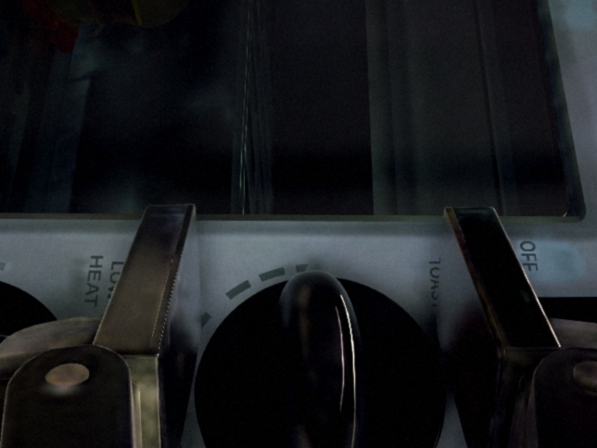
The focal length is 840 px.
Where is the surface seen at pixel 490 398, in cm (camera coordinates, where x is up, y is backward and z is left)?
(-1.9, -9.4, -2.1)

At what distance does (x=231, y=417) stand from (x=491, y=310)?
4.5 centimetres

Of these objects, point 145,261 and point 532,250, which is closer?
point 145,261

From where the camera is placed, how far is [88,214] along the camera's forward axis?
0.140 m

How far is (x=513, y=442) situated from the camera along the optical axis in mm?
90

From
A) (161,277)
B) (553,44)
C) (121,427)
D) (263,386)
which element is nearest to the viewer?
(121,427)

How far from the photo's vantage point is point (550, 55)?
0.520ft

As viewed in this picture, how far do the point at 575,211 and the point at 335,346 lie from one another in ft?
0.188

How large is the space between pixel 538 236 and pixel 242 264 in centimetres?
4.8

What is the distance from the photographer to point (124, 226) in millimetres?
137

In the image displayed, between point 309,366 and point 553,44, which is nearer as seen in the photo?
point 309,366

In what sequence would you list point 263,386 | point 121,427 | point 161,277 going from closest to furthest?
point 121,427, point 161,277, point 263,386

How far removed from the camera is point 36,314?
129 mm

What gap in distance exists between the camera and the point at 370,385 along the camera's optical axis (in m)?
0.123

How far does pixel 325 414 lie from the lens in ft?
0.348

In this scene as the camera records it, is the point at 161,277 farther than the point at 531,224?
No

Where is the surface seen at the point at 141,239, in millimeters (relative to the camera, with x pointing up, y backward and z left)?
(-2, -111, 21)

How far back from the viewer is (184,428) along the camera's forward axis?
0.399ft

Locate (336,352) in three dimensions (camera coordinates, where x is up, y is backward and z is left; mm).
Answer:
(-17, -109, -5)

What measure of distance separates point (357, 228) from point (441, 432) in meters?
0.035

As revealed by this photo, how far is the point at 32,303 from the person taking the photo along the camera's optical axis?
13.0cm

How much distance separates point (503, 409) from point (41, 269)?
0.252 ft

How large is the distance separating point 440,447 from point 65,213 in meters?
0.071
